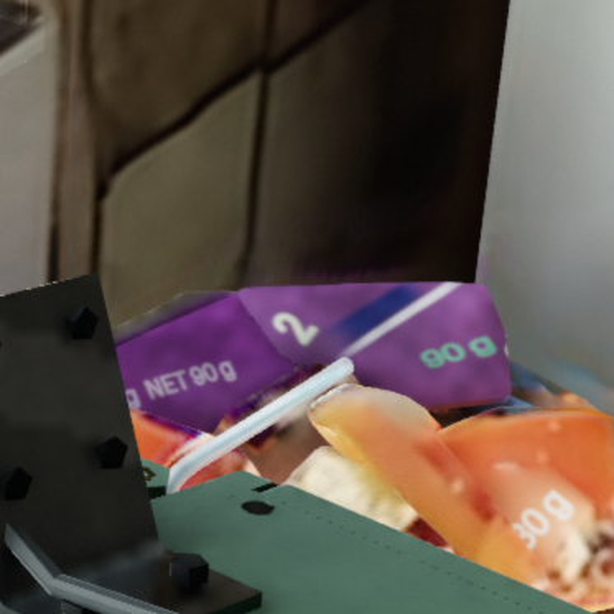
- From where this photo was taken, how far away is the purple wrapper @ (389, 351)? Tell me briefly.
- About 25.7 inches.
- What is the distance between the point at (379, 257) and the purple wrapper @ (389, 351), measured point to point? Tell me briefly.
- About 10.7 inches.
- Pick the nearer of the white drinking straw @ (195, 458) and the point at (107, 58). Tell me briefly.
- Going with the white drinking straw @ (195, 458).
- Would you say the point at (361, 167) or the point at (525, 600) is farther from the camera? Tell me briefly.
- The point at (361, 167) is farther.
